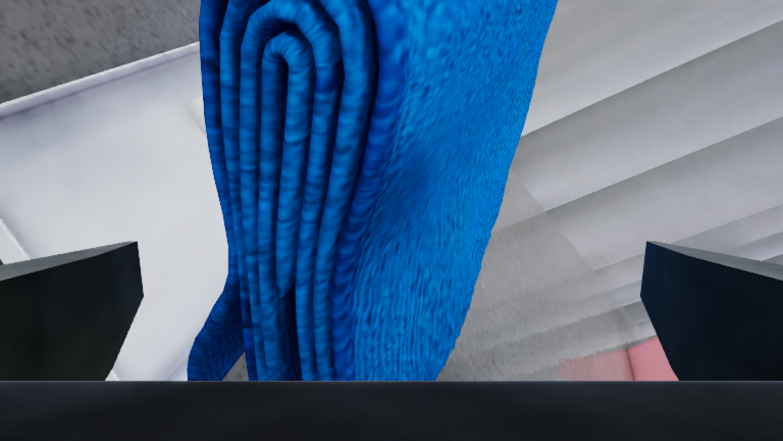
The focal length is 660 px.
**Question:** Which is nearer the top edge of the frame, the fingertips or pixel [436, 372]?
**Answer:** the fingertips

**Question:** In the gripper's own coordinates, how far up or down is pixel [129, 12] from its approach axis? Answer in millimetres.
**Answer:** up by 46 mm

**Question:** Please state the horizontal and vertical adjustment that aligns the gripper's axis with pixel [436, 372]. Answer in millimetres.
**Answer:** right by 10 mm and down by 34 mm

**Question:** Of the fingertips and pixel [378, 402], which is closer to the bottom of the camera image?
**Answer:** pixel [378, 402]

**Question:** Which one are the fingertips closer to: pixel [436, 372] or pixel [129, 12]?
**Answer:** pixel [436, 372]

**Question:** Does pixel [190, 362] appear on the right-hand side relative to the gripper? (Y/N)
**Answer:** N

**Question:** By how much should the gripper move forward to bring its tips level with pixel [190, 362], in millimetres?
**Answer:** 16 mm

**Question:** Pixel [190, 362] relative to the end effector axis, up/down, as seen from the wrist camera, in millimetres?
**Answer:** down by 25 mm

